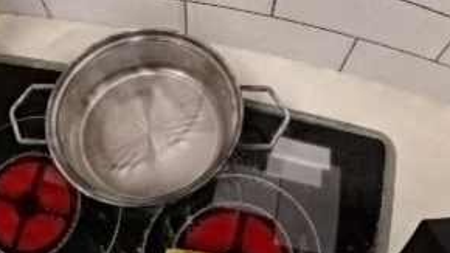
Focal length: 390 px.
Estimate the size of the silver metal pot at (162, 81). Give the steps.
Real span ≈ 9.9 cm
Edge pixels: (57, 167), (230, 68)
Apparent span = √((230 - 57)² + (167 - 68)²) = 199 px
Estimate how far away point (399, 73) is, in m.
0.213
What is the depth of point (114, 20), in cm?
24.1
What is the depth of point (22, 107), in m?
0.222
